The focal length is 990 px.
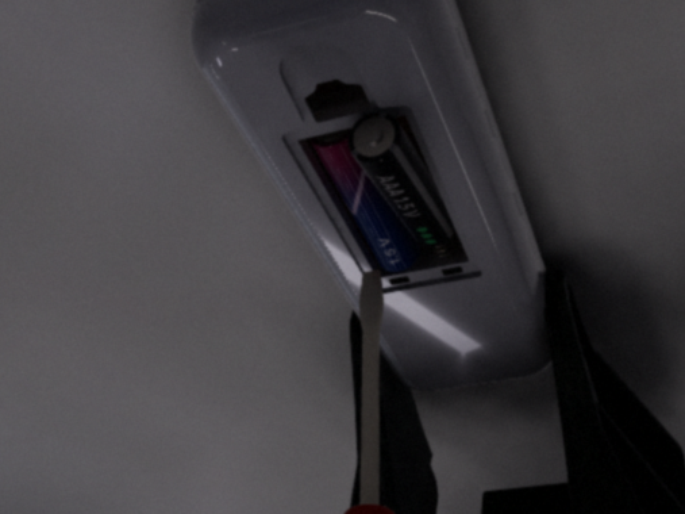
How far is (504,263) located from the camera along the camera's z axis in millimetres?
218

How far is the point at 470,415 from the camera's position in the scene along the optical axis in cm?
31.8

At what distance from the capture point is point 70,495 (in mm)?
385

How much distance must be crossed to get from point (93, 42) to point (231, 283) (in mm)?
83

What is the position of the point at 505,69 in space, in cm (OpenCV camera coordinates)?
(3.3, -3.7, 20.1)

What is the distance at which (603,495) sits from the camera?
0.756 ft

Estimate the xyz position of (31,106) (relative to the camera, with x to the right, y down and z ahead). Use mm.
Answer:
(-66, -32, 215)

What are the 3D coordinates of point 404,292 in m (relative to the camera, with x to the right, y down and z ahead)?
(0.014, 0.008, 0.229)

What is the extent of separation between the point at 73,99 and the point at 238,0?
0.185ft

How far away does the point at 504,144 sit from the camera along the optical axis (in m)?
0.22

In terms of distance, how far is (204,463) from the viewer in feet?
1.17

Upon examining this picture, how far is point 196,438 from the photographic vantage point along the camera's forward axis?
1.115 ft

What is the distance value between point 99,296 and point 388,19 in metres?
0.14

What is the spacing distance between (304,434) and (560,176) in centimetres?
14.8

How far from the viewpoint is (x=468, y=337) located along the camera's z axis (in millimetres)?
243

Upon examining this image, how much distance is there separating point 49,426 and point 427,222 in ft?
0.62

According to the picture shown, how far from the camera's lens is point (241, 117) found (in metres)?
0.19

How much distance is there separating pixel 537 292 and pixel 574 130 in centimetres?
4.1
